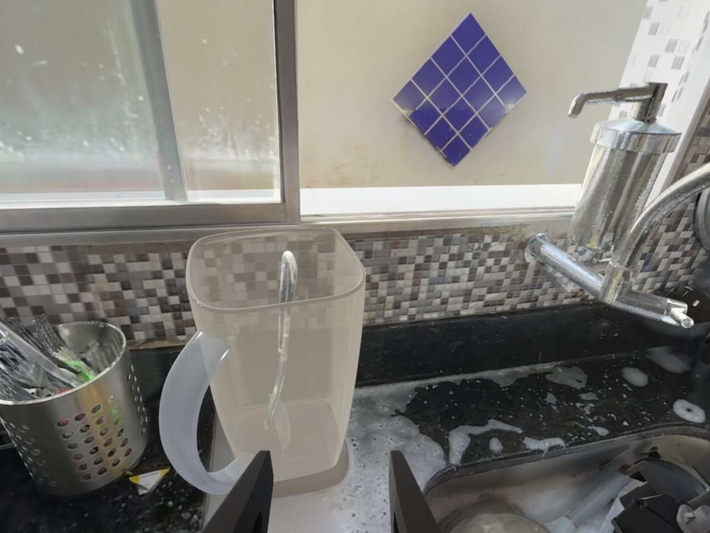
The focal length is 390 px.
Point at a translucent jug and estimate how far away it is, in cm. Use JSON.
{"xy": [290, 369], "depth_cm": 31.9}
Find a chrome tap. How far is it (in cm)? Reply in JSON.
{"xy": [619, 191], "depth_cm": 39.5}
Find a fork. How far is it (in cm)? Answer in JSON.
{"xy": [60, 353], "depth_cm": 39.3}
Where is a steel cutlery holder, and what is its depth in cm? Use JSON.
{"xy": [71, 459], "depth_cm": 36.1}
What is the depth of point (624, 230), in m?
0.413
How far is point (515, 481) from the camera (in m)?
0.504
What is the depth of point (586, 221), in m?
0.426
